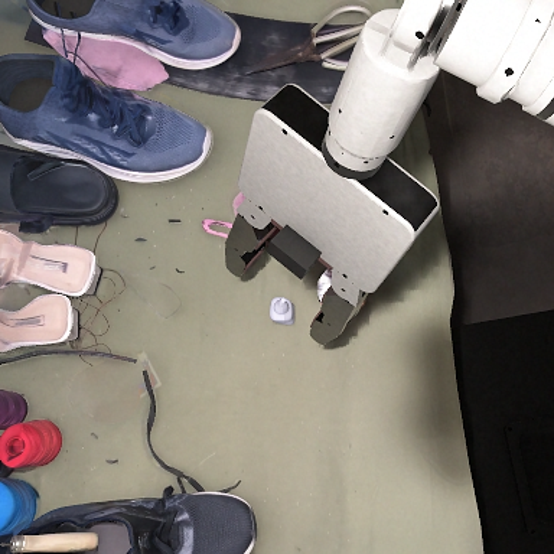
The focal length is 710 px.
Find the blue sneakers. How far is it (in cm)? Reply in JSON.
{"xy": [110, 120], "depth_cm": 86.1}
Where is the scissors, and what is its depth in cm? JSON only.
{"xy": [315, 58], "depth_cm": 98.0}
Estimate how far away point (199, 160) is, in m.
0.900
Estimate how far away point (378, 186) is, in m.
0.530
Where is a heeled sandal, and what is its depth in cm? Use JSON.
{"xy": [48, 266], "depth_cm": 81.4}
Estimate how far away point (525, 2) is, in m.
0.364
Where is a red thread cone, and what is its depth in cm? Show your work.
Location: (42, 442)
Endpoints: (31, 421), (31, 465)
Size in the image = 465 - 421 = 44 px
Physical size ≈ 4.6 cm
Distance = focal length * physical size / size in the image = 710 * 4.6 / 44 = 74.2 cm
